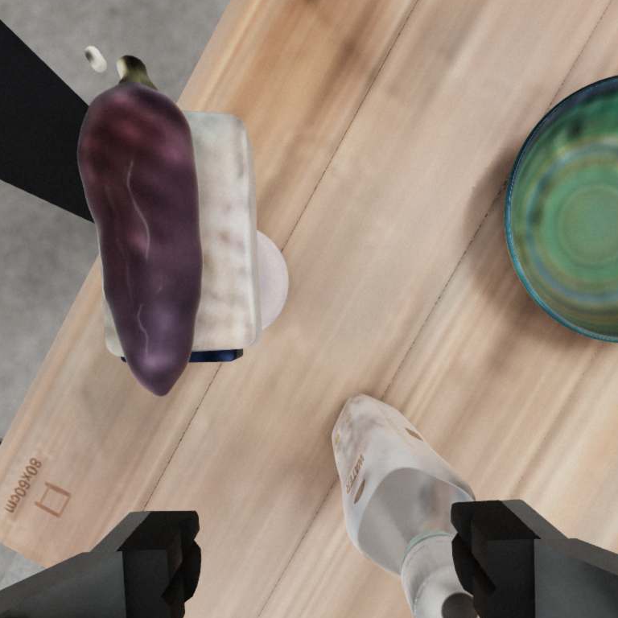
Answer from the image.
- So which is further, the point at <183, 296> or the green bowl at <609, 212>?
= green bowl at <609, 212>
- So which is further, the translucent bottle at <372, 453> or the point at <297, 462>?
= point at <297, 462>
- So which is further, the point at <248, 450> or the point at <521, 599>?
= point at <248, 450>
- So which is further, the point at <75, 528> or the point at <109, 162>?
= point at <75, 528>
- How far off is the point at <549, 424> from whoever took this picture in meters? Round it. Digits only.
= 0.33
